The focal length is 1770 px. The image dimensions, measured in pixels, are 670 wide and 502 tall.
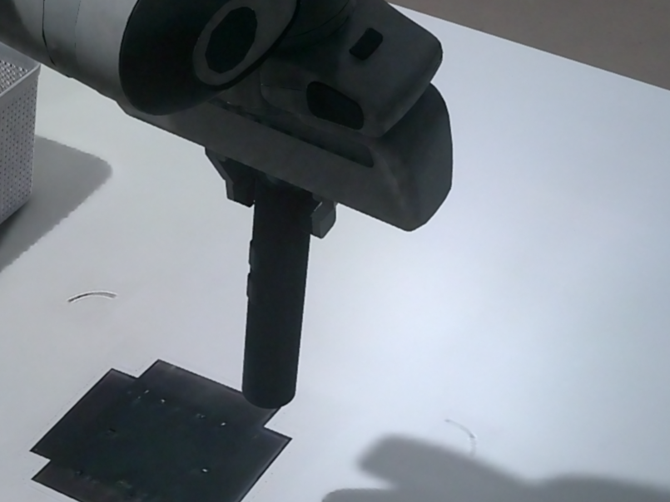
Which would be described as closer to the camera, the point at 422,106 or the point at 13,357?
the point at 422,106

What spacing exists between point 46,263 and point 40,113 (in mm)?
216

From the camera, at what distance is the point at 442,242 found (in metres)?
1.429

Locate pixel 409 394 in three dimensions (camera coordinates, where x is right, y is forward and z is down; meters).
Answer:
(0.053, 1.278, 0.104)

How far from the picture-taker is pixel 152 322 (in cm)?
132.5

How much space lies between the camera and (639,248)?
1439mm

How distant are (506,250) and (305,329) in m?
0.196

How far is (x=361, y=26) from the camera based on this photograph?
883 mm

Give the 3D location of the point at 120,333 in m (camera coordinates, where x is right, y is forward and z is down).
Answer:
(-0.159, 1.312, 0.061)

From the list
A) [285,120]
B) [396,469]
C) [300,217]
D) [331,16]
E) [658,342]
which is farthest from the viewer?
[658,342]

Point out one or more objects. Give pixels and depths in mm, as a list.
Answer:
- black cylinder [261, 381]: 1079 mm

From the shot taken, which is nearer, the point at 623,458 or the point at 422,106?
the point at 422,106

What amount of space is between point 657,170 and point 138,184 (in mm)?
446

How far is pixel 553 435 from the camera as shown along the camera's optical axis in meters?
1.253

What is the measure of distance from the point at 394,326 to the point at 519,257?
5.55 inches

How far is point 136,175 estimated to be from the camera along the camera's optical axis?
1477 millimetres

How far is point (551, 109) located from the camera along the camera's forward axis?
160.3 cm

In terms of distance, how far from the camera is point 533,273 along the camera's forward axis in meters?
1.404
